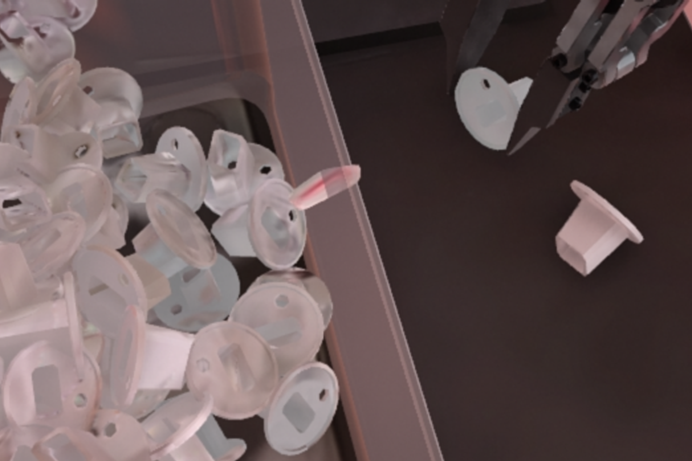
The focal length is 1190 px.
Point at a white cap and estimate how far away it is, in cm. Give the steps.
Location: (290, 398)
Edge pixels: (274, 449), (326, 365)
Size in the image = sqrt((326 - 274)^2 + (449 - 365)^2) = 99 px
Actual size: about 3.3 cm
Distance from the camera = focal length * actual size / size in the image = 1190 * 3.3 / 99 = 39.7 cm
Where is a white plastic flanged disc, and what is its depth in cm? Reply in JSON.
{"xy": [579, 239], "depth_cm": 43.9}
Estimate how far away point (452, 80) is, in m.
0.456
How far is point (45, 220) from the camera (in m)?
0.397
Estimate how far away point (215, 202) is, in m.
0.458
